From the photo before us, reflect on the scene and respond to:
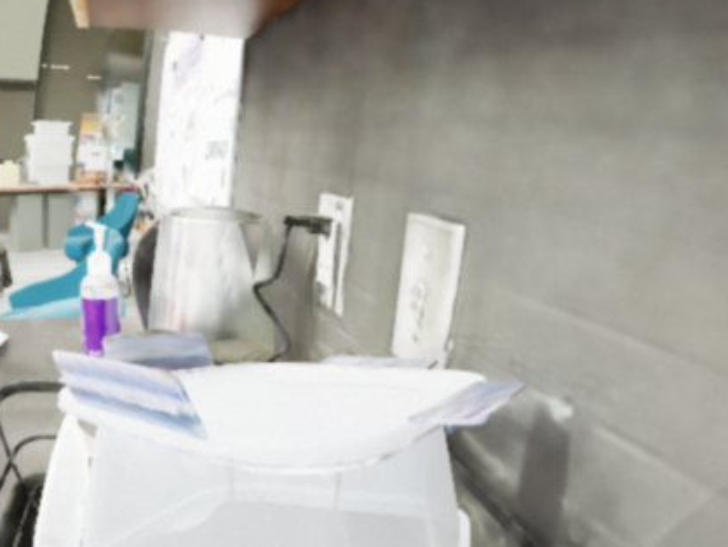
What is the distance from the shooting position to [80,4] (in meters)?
0.57

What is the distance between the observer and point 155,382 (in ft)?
0.46

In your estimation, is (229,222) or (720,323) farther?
(229,222)

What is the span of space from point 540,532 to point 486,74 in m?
0.28

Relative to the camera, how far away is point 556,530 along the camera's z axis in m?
0.25

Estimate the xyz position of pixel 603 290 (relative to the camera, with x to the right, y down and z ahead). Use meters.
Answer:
(0.116, 0.008, 0.229)

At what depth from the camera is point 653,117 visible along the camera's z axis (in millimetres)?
198

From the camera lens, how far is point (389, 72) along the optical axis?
401 millimetres

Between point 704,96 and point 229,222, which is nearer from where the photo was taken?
point 704,96

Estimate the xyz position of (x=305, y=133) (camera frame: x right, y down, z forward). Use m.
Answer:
(-0.066, -0.160, 0.567)

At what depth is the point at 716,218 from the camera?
0.17m

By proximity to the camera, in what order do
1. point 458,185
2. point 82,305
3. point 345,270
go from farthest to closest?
point 82,305, point 345,270, point 458,185

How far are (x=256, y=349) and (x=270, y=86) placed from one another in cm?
41.8

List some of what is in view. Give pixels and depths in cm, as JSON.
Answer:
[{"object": "food storage container", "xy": [302, 424], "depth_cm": 18.6}]

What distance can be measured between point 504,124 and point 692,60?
0.413 feet

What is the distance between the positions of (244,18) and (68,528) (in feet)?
2.31

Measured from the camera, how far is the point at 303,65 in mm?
572

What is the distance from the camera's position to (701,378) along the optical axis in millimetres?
181
